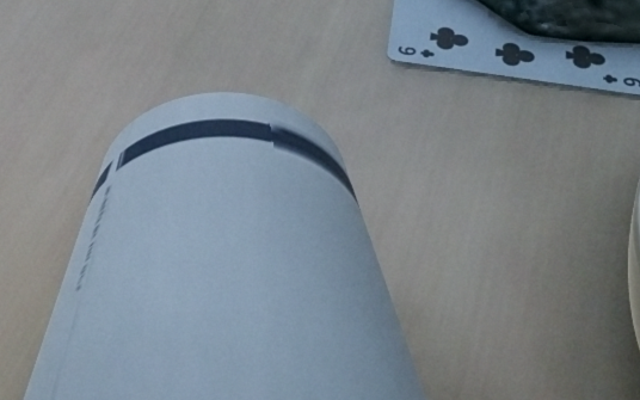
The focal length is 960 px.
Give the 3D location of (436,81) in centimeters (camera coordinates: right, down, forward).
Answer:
(3.8, -3.9, 32.5)

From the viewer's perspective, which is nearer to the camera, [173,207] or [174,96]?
[173,207]

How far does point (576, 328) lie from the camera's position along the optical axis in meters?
0.27

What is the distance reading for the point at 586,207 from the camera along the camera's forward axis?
0.971 ft

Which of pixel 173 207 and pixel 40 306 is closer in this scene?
pixel 173 207

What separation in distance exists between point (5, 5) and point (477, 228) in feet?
0.60

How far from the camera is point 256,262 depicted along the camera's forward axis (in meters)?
0.15

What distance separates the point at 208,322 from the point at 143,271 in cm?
1.7

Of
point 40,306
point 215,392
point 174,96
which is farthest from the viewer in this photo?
point 174,96

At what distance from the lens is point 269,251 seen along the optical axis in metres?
0.15

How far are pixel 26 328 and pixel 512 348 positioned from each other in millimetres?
130

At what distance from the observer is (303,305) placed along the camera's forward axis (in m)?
0.14

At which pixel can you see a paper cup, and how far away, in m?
(149, 358), 0.133 m

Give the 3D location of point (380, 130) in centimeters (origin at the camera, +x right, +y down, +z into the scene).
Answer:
(1.9, -2.2, 30.9)

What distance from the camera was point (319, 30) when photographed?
13.24 inches

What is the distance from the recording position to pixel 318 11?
13.49 inches

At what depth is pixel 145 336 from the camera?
137 millimetres

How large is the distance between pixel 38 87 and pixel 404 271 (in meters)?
0.13
